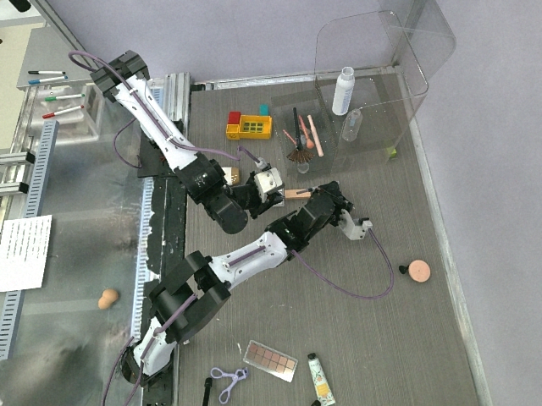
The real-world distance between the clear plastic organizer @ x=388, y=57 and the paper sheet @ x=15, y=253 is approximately 116 centimetres.
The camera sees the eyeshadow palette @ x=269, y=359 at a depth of 76 centimetres.
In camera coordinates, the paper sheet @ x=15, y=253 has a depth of 89 centimetres.
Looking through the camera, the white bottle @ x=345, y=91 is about 77 centimetres away.
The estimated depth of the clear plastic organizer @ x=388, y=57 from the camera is 78 centimetres.
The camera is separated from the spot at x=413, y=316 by 78 centimetres.
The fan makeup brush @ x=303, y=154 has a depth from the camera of 88 centimetres.
